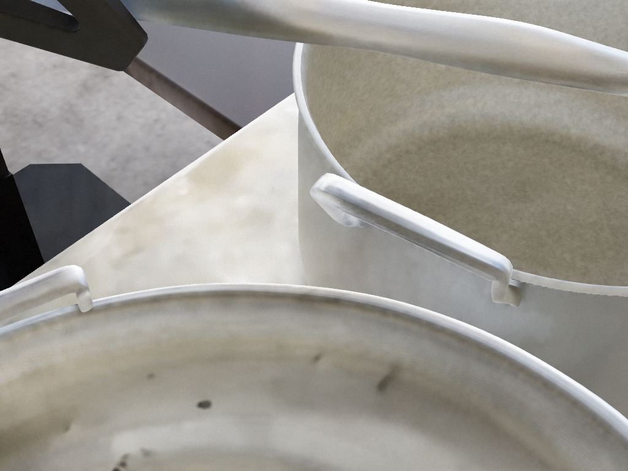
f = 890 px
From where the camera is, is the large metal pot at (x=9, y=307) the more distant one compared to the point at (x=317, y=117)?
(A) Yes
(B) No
(B)

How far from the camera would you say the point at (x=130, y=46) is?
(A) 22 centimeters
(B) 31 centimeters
(A)

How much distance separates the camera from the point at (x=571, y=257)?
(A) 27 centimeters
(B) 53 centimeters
(B)

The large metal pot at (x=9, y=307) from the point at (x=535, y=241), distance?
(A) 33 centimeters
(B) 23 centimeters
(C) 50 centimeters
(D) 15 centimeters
(A)

